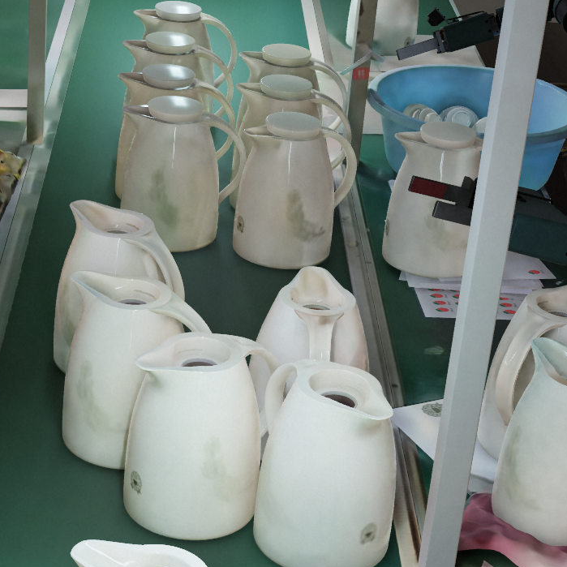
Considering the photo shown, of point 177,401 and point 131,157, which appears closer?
point 177,401

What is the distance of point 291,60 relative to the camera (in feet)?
8.486

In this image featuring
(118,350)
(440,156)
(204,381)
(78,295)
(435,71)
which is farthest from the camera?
(435,71)

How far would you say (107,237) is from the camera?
6.318 ft

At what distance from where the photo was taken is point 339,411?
1603 mm

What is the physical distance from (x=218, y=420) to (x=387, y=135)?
44.86 inches

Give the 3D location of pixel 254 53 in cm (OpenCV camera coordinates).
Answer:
(-4.9, -38.8, 263.9)

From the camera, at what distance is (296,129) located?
2.286m

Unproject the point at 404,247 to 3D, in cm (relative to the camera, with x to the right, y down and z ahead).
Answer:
(18.0, -5.3, 233.8)

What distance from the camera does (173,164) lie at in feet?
7.572

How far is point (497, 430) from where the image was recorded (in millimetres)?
1892

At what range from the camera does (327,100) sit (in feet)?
8.114

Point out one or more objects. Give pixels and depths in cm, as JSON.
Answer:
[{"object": "closed white pitcher", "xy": [294, 220], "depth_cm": 230.8}]

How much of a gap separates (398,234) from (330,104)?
26.8cm

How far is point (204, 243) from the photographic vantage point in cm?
238.2

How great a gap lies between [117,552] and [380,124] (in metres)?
1.713

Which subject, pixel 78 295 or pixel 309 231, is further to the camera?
pixel 309 231

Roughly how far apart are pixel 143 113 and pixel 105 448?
0.705 metres
